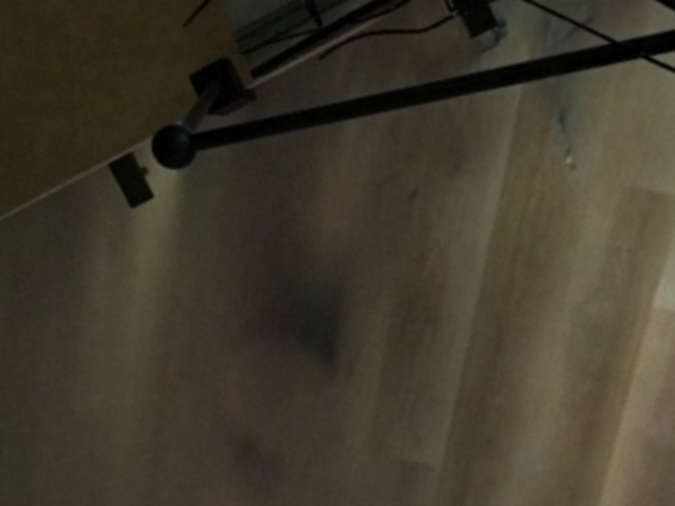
(1) depth from camera for the surface at (x=95, y=114)
Answer in metres.
Solution: 1.50 m.
(2) depth from camera for the surface at (x=13, y=206)
Answer in metres.
Solution: 1.57 m.
(3) depth from camera for the surface at (x=161, y=53)
Answer in metres.
Solution: 1.46 m.
